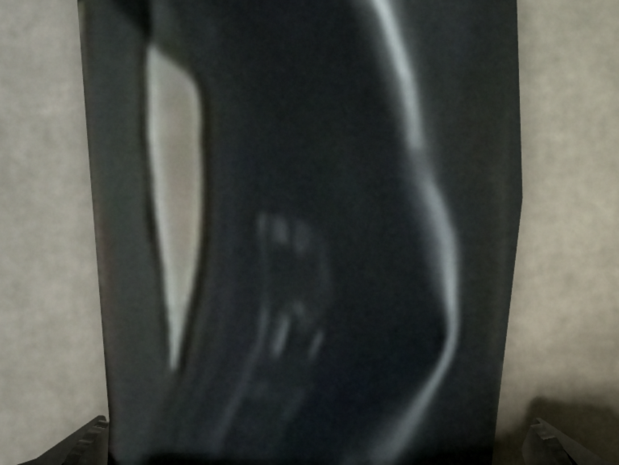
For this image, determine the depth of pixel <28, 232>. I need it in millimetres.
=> 191
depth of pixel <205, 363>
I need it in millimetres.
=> 166
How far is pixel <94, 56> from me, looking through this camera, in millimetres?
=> 163
